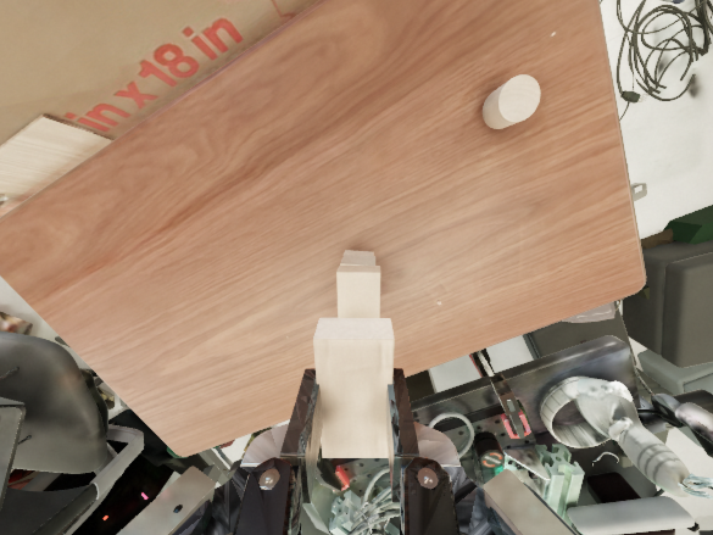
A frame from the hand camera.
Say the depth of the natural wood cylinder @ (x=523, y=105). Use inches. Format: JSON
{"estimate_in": 7.2}
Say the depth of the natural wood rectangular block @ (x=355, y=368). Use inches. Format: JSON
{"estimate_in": 3.8}
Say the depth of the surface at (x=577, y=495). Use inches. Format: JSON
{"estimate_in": 12.7}
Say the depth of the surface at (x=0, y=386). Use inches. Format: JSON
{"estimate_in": 25.9}
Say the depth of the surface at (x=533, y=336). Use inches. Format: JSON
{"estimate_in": 37.2}
